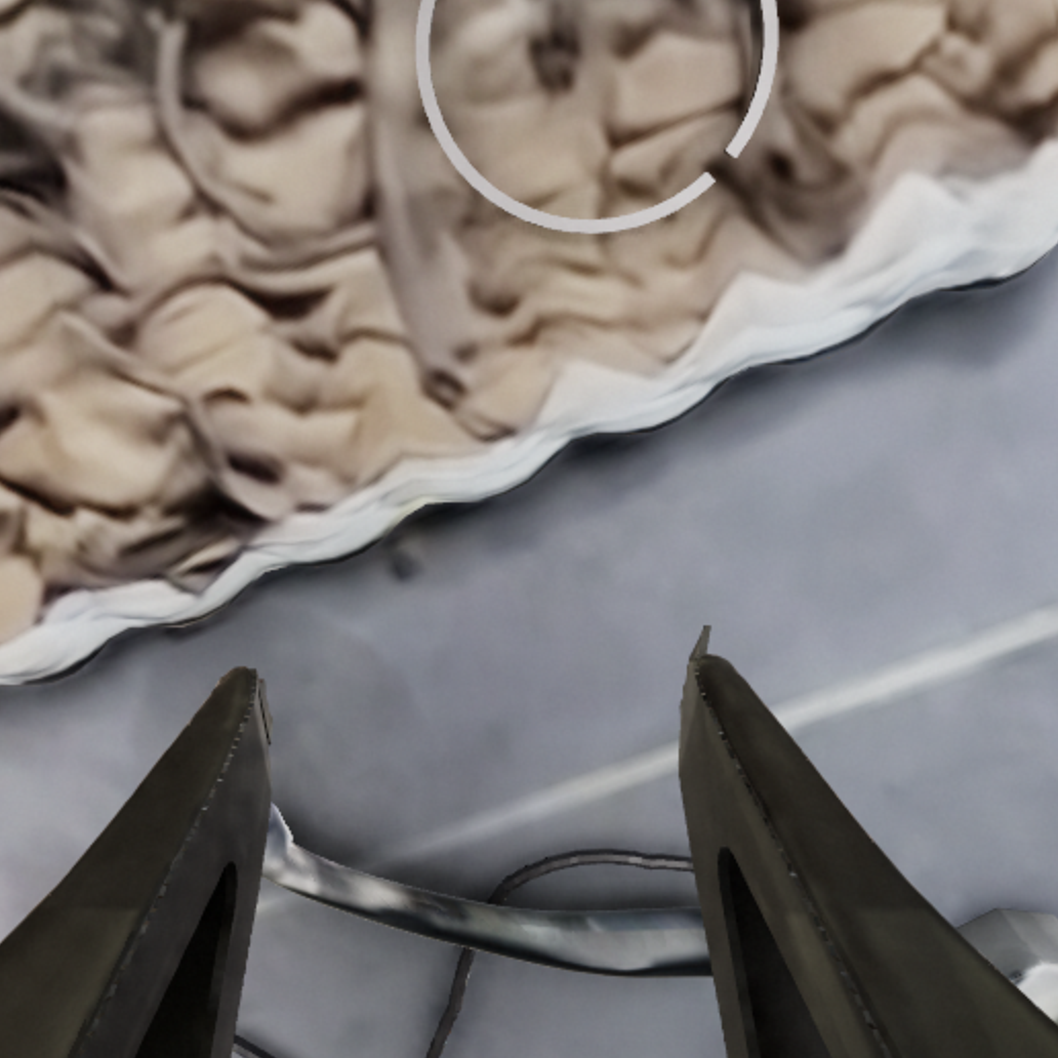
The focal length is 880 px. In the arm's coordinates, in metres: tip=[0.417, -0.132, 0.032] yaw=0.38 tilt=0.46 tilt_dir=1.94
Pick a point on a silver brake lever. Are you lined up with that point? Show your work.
Silver brake lever: pixel (548, 944)
Spot straight below the gripper: (475, 498)
Gap right in the image ≈ 0.017 m
Gap up in the image ≈ -0.101 m
Image right, in the arm's axes = (cos(yaw), sin(yaw)) = (cos(0.38), sin(0.38)) = (0.929, 0.371)
Image up, in the arm's axes = (-sin(yaw), cos(yaw)) = (-0.371, 0.929)
Move = gap right × image right + gap up × image up = 0.017 × (0.929, 0.371) + (-0.101) × (-0.371, 0.929) = (0.053, -0.088) m
New position = tip + move = (0.417, -0.132) + (0.053, -0.088) = (0.470, -0.220) m
Length of the move = √(0.053² + (-0.088)²) = 0.103 m
Lined up (within 0.02 m)? 0.103 ≥ 0.02, so no
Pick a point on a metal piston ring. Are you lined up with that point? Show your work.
Metal piston ring: pixel (423, 46)
Spot straight below the gripper: (475, 498)
Gap right in the image ≈ -0.009 m
Gap up in the image ≈ 0.089 m
Image right, in the arm's axes = (cos(yaw), sin(yaw)) = (cos(0.38), sin(0.38)) = (0.929, 0.371)
Image up, in the arm's axes = (-sin(yaw), cos(yaw)) = (-0.371, 0.929)
Move = gap right × image right + gap up × image up = -0.009 × (0.929, 0.371) + 0.089 × (-0.371, 0.929) = (-0.041, 0.079) m
New position = tip + move = (0.417, -0.132) + (-0.041, 0.079) = (0.376, -0.053) m
Length of the move = √((-0.041)² + 0.079²) = 0.089 m
Lined up (within 0.02 m)? 0.089 ≥ 0.02, so no
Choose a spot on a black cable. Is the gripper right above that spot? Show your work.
Black cable: pixel (655, 864)
Spot straight below the gripper: (475, 498)
Gap right in the image ≈ 0.042 m
Gap up in the image ≈ -0.089 m
Image right, in the arm's axes = (cos(yaw), sin(yaw)) = (cos(0.38), sin(0.38)) = (0.929, 0.371)
Image up, in the arm's axes = (-sin(yaw), cos(yaw)) = (-0.371, 0.929)
Move = gap right × image right + gap up × image up = 0.042 × (0.929, 0.371) + (-0.089) × (-0.371, 0.929) = (0.072, -0.067) m
New position = tip + move = (0.417, -0.132) + (0.072, -0.067) = (0.489, -0.199) m
Length of the move = √(0.072² + (-0.067)²) = 0.098 m
Lined up (within 0.02 m)? 0.098 ≥ 0.02, so no
